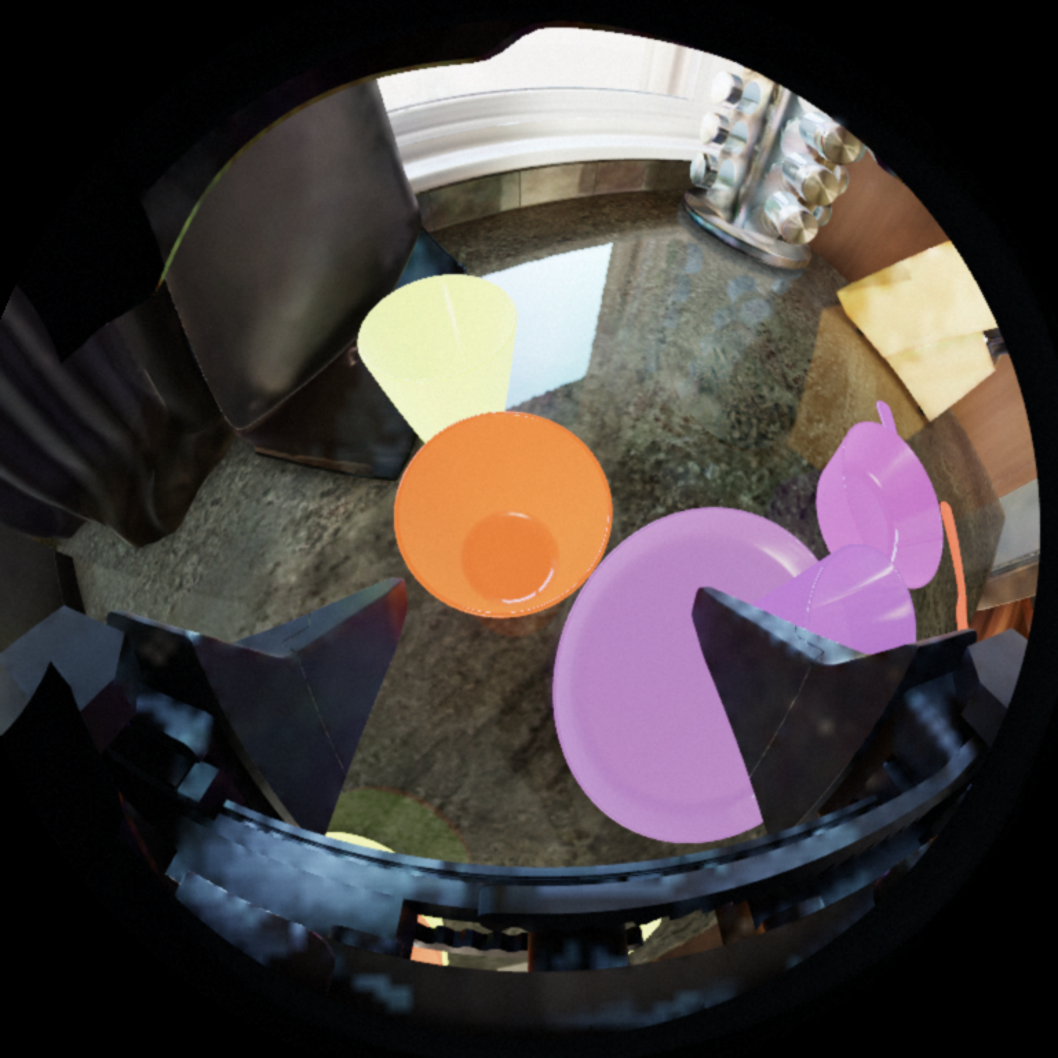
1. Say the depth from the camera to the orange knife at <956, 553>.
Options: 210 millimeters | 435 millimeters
210 millimeters
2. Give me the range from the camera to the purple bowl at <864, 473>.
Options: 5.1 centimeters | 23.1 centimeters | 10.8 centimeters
23.1 centimeters
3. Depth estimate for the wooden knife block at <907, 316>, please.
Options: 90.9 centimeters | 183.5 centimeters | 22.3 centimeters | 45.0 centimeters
22.3 centimeters
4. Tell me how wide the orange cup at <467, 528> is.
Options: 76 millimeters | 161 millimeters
76 millimeters
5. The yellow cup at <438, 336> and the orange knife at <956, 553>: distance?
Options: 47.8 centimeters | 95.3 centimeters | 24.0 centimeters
47.8 centimeters
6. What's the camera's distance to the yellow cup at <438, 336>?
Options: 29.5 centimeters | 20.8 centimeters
20.8 centimeters
